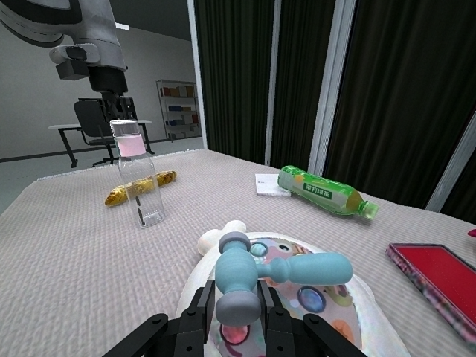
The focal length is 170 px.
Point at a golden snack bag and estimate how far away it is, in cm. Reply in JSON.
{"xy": [118, 192], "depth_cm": 42.9}
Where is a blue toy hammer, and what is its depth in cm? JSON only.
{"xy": [229, 265], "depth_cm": 13.5}
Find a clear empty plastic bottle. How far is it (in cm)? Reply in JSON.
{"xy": [136, 166], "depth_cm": 29.9}
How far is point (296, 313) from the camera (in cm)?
14.8
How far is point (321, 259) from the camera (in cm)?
14.8
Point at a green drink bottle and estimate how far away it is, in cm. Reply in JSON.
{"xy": [289, 178], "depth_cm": 42.6}
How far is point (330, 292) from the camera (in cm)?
16.4
